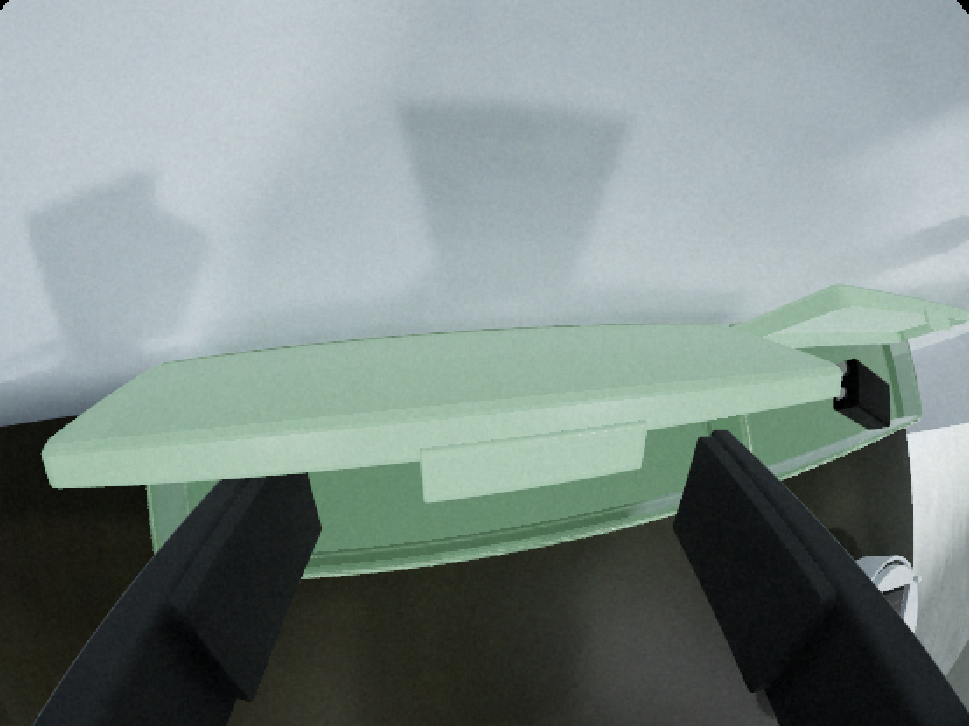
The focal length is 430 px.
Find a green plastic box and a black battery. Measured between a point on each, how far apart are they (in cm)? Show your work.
Green plastic box: pixel (488, 469), depth ≈ 6.4 cm
Black battery: pixel (863, 392), depth ≈ 15.4 cm
Gap across the image ≈ 18.9 cm
Depth gap = 15.4 - 6.4 = 9.0 cm
Total distance = sqrt(gap across the image^2 + depth gap^2) = sqrt(18.9^2 + 9.0^2) = 20.9 cm
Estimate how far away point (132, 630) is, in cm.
3.0
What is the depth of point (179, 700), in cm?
3.3
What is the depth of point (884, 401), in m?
0.158
